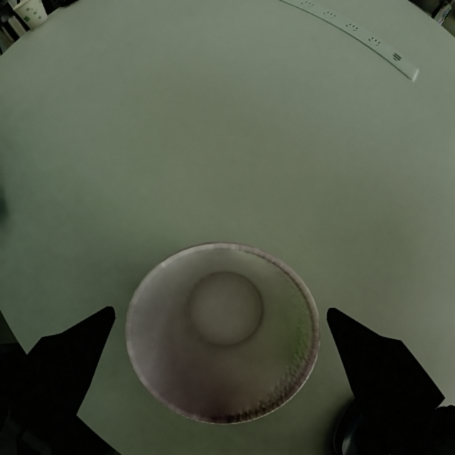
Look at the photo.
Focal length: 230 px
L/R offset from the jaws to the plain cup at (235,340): Right 0.008 m.
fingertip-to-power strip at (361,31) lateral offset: Right 0.213 m.
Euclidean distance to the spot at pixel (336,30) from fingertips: 0.389 m.
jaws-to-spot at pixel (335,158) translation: Right 0.098 m, up 0.067 m, forward 0.110 m.
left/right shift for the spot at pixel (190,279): Left 0.019 m.
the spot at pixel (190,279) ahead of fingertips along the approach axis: 0.036 m.
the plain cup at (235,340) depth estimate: 0.149 m.
